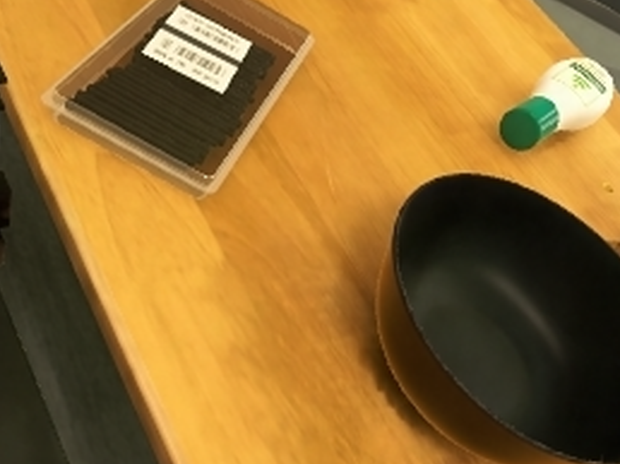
As for pixel column 568, row 193 and the black bowl seen at column 537, row 294, the farther away is pixel column 568, row 193.
The distance from the camera to the clear plastic box seen at column 171, row 51 is 0.408 metres.
Comparing the white dressing bottle seen at column 563, row 99 and pixel column 200, row 381, the more distant object is the white dressing bottle seen at column 563, row 99.
A straight line from pixel column 200, row 381 to the white dressing bottle seen at column 563, row 99 would be 0.405 metres long.
The depth of pixel column 565, row 229 is 0.392 metres.
The estimated depth of pixel column 344, row 90 from the camera is 0.501 metres.
The z-distance from the camera to pixel column 493, row 155 is 0.530 metres.
